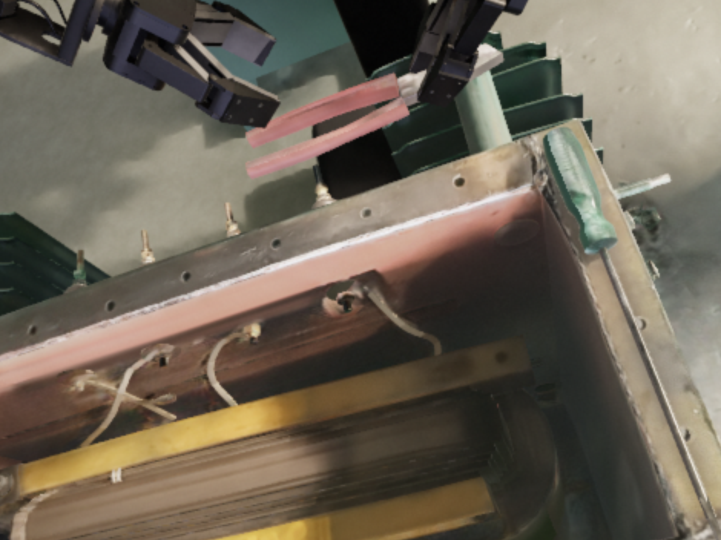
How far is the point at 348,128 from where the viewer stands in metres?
0.578

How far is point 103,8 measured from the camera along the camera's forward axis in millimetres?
492

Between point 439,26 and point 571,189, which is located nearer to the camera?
point 439,26

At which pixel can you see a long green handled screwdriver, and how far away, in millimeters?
[595, 241], 590 millimeters

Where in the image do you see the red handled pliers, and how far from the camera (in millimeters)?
(306,151), 581 millimeters

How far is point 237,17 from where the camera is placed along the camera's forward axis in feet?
1.888

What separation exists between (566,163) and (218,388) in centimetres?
50.5

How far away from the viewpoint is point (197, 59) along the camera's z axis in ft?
1.678

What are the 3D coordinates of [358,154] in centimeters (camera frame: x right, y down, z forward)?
(-0.4, -28.5, 169.8)

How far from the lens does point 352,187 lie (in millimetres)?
1662

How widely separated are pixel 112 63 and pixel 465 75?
10.20 inches

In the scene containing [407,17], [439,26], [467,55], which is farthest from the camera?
[407,17]

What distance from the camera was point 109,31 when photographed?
50.2cm

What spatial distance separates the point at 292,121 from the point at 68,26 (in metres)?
0.192

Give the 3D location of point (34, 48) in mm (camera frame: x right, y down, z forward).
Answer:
(-231, -159, 500)

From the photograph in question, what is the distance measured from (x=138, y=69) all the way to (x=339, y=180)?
118.6cm

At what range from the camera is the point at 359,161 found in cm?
168.7

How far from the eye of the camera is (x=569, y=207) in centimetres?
61.8

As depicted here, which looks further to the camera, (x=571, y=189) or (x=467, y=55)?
(x=571, y=189)
